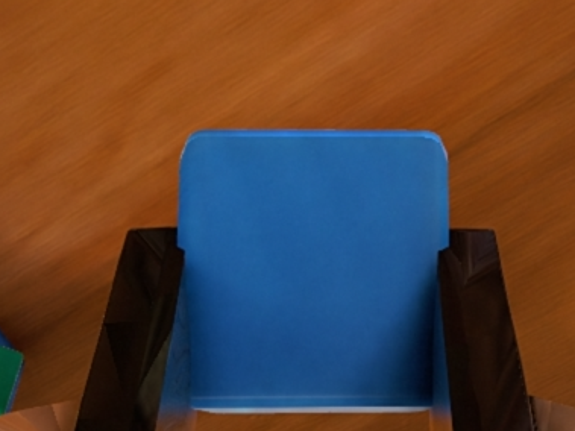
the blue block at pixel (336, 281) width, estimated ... 2.6 centimeters
